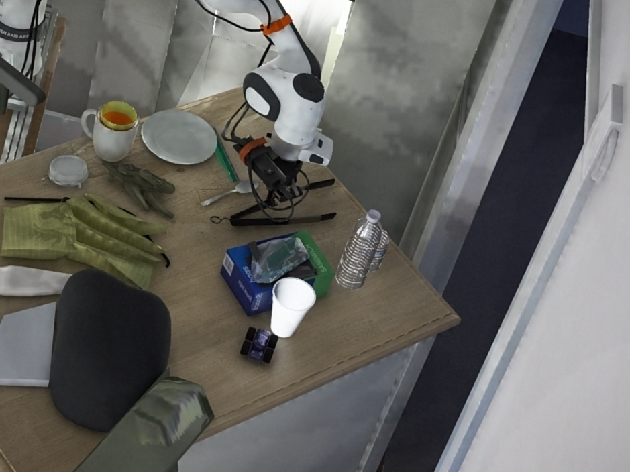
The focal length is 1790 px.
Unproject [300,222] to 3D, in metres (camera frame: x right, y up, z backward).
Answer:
(-0.032, 0.030, -3.866)

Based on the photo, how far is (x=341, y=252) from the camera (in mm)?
3856

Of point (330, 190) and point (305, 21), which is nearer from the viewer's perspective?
point (330, 190)

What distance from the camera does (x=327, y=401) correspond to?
149.67 inches

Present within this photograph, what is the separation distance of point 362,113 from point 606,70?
144.8 centimetres

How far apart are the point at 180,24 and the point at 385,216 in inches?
32.78

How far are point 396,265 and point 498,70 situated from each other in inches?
18.60

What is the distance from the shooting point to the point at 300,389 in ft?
11.746

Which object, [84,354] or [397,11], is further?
[397,11]

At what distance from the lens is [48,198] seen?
376.2 centimetres

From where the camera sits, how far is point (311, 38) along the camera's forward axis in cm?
473.4

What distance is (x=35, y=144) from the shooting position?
396.1cm

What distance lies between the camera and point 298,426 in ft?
12.473

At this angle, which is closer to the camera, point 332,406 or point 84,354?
point 84,354

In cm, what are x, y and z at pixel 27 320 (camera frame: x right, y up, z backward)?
(-56.0, -16.4, -350.2)

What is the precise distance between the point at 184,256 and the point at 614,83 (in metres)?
1.322

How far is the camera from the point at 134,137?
3834mm
